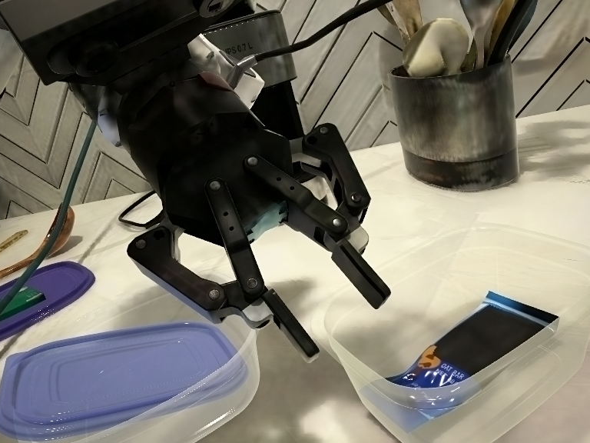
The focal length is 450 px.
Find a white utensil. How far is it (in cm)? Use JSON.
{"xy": [435, 56], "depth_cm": 52.9}
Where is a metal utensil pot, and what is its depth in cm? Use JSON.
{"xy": [459, 130], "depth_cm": 49.8}
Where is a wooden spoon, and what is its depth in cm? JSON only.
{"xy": [25, 262], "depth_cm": 71.1}
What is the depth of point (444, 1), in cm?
69.4
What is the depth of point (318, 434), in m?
0.27
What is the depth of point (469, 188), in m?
0.52
